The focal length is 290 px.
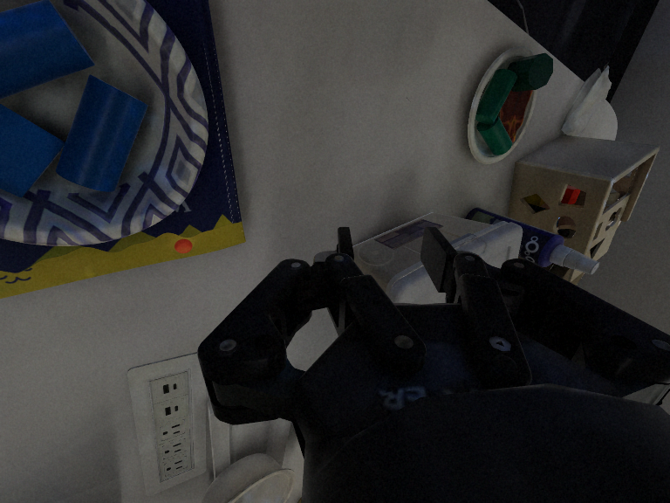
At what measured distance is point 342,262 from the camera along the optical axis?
4.84 inches

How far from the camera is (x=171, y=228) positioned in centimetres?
23.8

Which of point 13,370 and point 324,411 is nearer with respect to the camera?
point 324,411

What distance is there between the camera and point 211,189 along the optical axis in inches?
9.50

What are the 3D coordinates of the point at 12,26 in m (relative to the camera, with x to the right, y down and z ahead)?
(-0.151, -0.105, 0.136)

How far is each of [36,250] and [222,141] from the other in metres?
0.148

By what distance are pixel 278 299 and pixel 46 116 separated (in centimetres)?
19.5

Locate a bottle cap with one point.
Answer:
(571, 263)

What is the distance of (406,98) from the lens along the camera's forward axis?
0.348 m

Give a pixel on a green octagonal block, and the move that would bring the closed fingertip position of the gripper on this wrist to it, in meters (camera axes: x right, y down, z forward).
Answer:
(530, 74), offset (0.220, -0.219, 0.197)

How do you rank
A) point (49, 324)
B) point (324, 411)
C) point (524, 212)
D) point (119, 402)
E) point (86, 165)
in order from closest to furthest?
point (324, 411) < point (86, 165) < point (49, 324) < point (119, 402) < point (524, 212)

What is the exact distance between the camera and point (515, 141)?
18.30 inches

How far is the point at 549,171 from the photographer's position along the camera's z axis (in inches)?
18.71

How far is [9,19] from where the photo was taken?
0.136m

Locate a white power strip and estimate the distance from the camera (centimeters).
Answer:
(174, 383), 35.3 centimeters

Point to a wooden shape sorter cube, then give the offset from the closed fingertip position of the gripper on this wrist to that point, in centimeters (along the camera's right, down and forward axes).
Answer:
(608, 169), offset (37.6, -11.4, 25.8)

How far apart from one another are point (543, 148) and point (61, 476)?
0.846 m

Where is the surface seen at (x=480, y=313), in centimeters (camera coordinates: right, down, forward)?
(4.4, 1.9, 8.8)

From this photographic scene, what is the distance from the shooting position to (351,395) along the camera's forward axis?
0.070 metres

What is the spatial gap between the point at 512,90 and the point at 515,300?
420 mm

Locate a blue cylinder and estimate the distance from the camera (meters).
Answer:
[95,130], 0.165 meters

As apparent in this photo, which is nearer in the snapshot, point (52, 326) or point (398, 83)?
point (52, 326)
